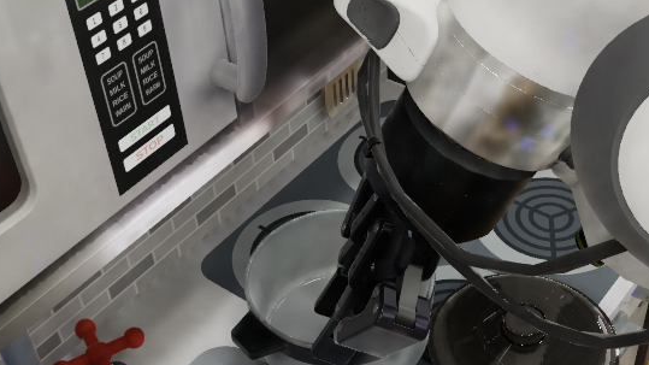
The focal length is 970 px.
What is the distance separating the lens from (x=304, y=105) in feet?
2.620

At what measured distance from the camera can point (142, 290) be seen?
0.715 m

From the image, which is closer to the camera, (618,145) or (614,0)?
(618,145)

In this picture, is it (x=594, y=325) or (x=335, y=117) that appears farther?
(x=335, y=117)

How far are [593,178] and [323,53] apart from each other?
0.921 feet

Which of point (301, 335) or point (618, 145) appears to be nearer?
point (618, 145)

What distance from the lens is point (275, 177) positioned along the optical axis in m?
0.801

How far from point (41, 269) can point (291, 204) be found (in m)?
0.349

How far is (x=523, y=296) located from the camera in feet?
2.183

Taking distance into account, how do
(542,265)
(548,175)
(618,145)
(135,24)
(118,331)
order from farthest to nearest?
(548,175), (118,331), (135,24), (542,265), (618,145)

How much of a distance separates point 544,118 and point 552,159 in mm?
30

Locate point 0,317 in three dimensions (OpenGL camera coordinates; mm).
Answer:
(-148, -62, -435)

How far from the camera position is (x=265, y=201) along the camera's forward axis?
78.0 centimetres

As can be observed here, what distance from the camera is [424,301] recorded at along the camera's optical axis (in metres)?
0.479

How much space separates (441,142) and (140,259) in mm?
324

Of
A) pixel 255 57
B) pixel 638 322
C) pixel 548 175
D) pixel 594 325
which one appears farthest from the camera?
pixel 638 322

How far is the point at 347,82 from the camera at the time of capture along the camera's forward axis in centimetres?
82.5

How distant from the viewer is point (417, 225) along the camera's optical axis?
0.427 meters

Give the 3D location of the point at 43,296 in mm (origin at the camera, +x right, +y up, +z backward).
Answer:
(-131, -53, -445)

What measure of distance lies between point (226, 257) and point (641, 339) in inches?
17.28

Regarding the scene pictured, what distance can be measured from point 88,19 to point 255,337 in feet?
0.856

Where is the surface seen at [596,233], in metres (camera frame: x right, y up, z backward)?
(0.123, -0.023, -0.448)

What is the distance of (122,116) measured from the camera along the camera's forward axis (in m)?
0.449
